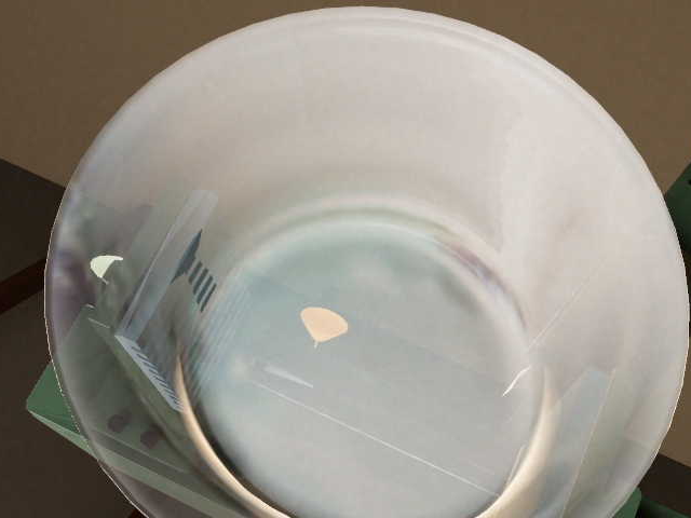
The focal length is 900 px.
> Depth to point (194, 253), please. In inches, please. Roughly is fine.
5 in.
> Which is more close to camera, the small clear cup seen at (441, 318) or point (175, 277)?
Point (175, 277).
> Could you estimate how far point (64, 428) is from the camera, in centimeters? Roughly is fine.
21 cm.
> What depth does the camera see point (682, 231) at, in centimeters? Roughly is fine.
48 cm.
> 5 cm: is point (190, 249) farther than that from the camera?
Yes.
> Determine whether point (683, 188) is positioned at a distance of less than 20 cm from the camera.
No.
